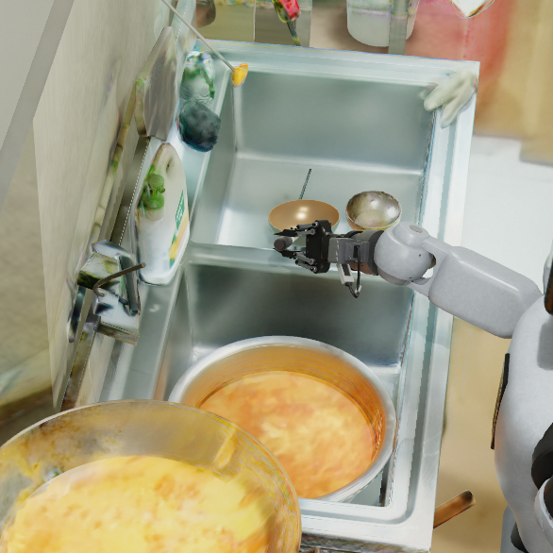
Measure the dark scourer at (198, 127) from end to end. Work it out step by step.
True size ≈ 8.0 cm
Edge pixels: (179, 121), (218, 133)
Size in the image = √((218 - 179)² + (133 - 121)²) = 41 px
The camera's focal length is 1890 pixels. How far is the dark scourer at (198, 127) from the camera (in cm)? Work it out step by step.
Distance from the camera = focal length · true size / size in the image = 1890 · 8.0 / 41 = 368.8 cm
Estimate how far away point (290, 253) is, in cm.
331.3
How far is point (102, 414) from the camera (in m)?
2.91
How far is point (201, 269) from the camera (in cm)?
339.2
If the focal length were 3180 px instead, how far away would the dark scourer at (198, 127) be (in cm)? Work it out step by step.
Distance from the camera = focal length · true size / size in the image = 3180 · 8.0 / 41 = 620.5 cm
